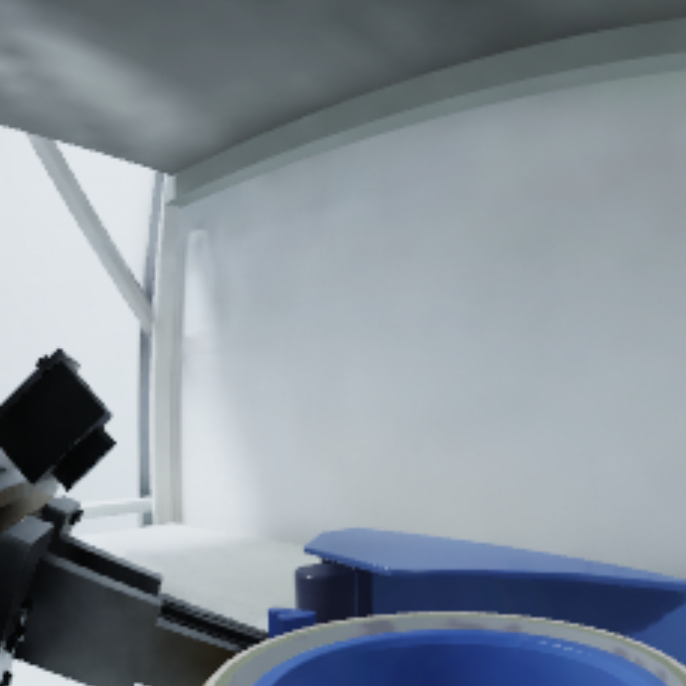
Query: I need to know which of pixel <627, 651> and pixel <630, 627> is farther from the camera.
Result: Pixel <630, 627> is further away.
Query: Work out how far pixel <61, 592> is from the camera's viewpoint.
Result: 113 millimeters.
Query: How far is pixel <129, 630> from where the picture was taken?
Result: Pixel <129, 630> sits about 117 millimeters away.
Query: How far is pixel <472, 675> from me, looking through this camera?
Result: Pixel <472, 675> sits about 112 millimeters away.
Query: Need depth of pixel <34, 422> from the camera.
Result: Pixel <34, 422> sits about 121 millimeters away.
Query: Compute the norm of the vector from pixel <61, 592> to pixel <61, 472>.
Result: approx 27 millimeters
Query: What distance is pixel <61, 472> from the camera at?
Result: 127 millimeters, roughly.
